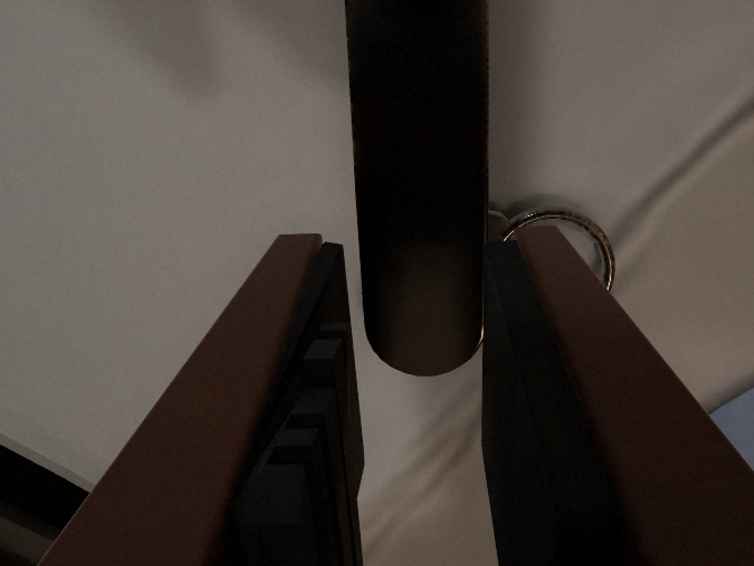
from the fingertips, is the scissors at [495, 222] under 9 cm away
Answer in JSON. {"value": true}
